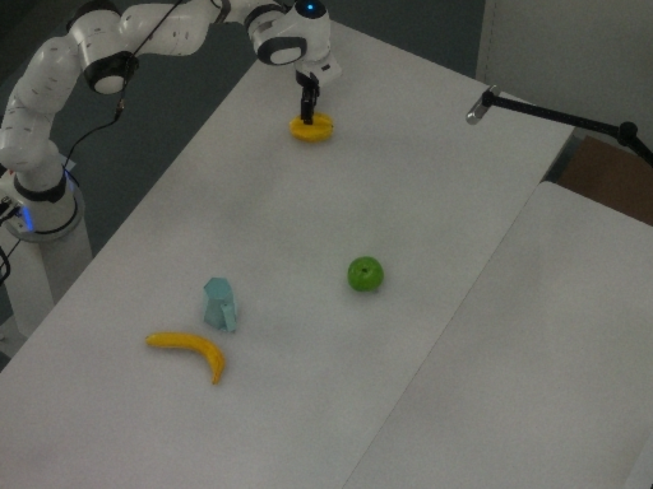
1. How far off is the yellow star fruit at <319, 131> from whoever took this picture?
Roughly 13.0 feet.
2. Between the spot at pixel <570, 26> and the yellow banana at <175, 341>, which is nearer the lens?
The yellow banana at <175, 341> is nearer the lens.
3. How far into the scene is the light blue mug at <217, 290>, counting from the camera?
Around 11.9 feet.
